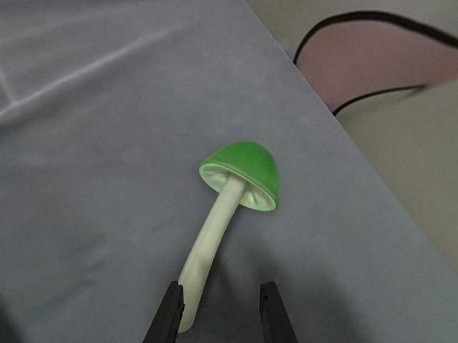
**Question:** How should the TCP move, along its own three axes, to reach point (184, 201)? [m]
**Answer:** The TCP reaches point (184, 201) after a tool-frame translation of 0.041 metres to the left, 0.013 metres up and 0.089 metres forward.

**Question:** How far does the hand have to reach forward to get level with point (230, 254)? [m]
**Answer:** About 0.073 metres.

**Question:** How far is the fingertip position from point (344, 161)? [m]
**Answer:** Around 0.212 metres to point (344, 161).

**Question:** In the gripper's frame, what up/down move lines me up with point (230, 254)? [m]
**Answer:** The up/down move of the end effector in its own frame that lines it up with point (230, 254) is 0.036 metres down.

